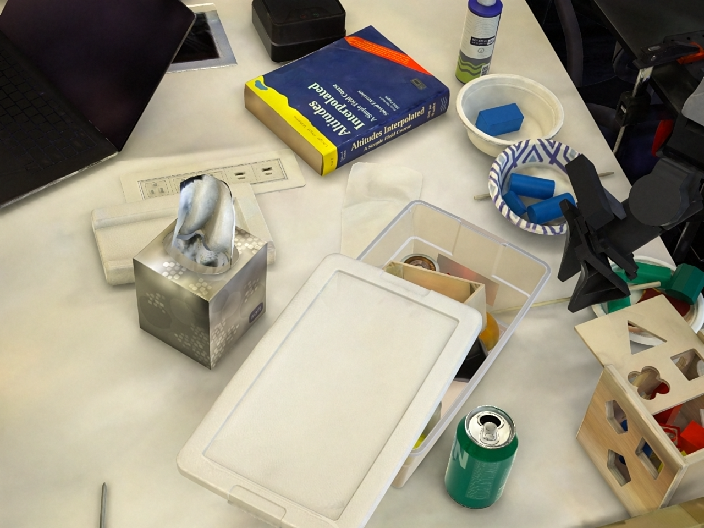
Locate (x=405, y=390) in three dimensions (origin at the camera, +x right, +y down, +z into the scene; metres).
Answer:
(0.056, 0.134, 1.227)

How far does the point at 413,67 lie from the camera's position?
1721mm

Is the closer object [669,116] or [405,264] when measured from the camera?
[405,264]

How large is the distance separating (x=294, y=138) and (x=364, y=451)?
58.6 cm

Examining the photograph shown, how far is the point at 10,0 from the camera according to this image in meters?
1.743

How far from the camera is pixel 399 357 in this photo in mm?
1256

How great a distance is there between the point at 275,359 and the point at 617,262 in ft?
1.381

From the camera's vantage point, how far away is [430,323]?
1287mm

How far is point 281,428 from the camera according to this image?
1.195 meters

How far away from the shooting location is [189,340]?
1.362 m

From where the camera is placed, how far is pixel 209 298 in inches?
50.62

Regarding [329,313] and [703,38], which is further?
[703,38]

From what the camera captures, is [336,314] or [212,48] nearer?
[336,314]

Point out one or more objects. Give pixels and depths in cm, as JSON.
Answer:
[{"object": "green soda can", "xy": [495, 432], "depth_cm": 120.6}, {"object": "thick blue book", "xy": [372, 80], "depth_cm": 169.3}, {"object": "tissue box", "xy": [191, 308], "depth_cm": 131.2}, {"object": "blue block", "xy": [497, 122], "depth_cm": 166.6}, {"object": "white bin lid", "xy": [331, 426], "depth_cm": 119.7}]

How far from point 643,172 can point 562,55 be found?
0.461 m

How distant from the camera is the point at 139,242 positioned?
4.862 feet

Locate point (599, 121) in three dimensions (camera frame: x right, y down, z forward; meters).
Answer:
(0.486, -0.279, 2.275)

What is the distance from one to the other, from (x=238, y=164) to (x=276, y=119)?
0.088 metres
